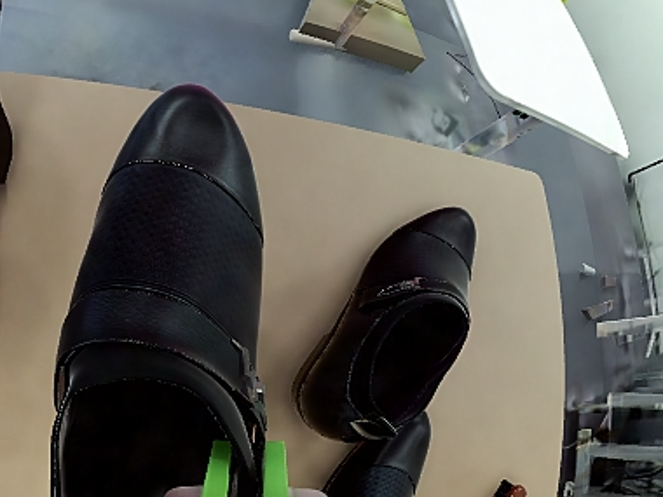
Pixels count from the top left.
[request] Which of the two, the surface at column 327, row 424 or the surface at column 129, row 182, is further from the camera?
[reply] surface at column 327, row 424
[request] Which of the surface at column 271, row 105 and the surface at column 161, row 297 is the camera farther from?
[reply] surface at column 271, row 105
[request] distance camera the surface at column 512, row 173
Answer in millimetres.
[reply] 528
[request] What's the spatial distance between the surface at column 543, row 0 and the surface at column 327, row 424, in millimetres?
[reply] 1167
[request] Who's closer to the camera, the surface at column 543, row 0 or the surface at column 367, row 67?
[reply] surface at column 543, row 0
